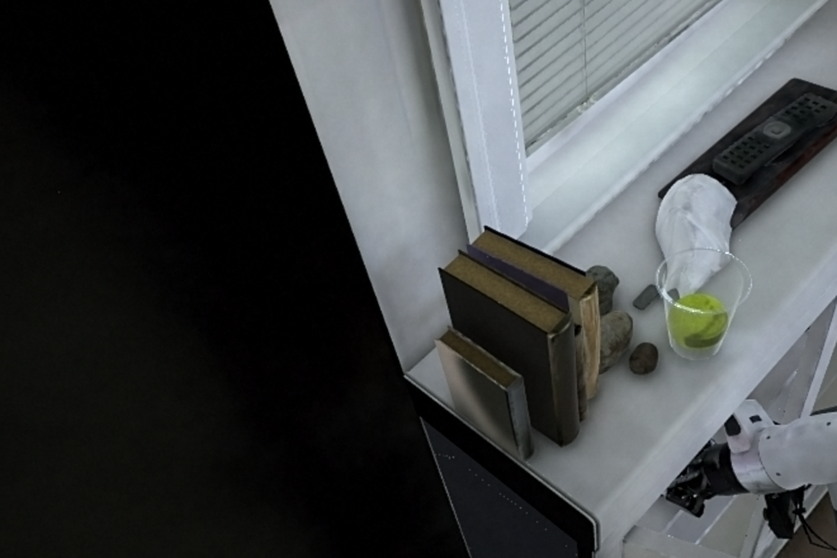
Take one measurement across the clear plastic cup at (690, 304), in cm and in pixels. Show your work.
Actual size ≈ 12.1 cm
Edge pixels: (669, 342), (720, 250)
Size in the image = √((720 − 669)² + (342 − 250)²) = 105 px
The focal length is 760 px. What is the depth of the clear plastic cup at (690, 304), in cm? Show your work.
Depth = focal length × actual size ÷ size in the image = 760 × 12.1 ÷ 105 = 87.6 cm
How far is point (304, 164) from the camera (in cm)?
69.7
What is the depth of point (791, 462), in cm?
97.7
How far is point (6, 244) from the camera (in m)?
0.548
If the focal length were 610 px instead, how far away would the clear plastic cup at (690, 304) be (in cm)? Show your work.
Depth = focal length × actual size ÷ size in the image = 610 × 12.1 ÷ 105 = 70.3 cm
